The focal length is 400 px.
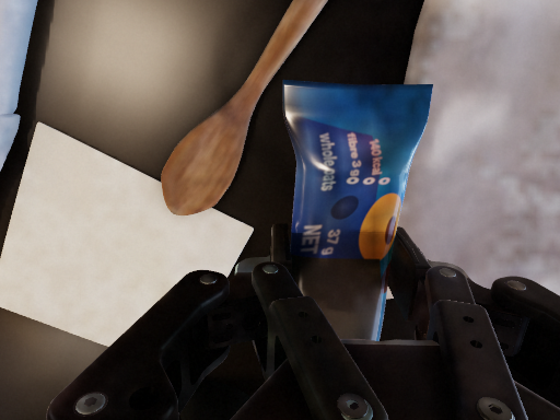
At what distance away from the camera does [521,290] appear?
11.6 centimetres

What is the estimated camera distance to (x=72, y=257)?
1.020 feet

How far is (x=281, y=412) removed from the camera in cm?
7.6

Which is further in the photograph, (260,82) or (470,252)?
(470,252)

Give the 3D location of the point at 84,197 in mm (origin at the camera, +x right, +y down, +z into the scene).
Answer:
(-145, -9, 293)

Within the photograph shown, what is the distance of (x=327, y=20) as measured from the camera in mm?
254

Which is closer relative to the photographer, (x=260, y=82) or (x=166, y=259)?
(x=260, y=82)

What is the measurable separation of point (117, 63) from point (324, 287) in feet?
0.680

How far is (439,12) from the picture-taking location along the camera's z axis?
0.782ft

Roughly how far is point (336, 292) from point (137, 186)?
0.190 meters

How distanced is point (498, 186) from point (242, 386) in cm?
27.1

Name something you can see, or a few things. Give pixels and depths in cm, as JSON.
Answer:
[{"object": "wooden spoon", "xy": [220, 154], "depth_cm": 27.9}, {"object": "white napkin", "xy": [69, 276], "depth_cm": 31.7}]

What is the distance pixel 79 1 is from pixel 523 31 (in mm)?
275

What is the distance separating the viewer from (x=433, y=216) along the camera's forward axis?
28.1 centimetres

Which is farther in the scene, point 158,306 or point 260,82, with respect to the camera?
point 260,82

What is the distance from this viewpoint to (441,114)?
0.841ft

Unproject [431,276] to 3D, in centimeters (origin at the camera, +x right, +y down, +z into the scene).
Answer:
(4.7, 2.1, 12.4)

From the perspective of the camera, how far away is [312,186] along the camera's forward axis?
0.470ft
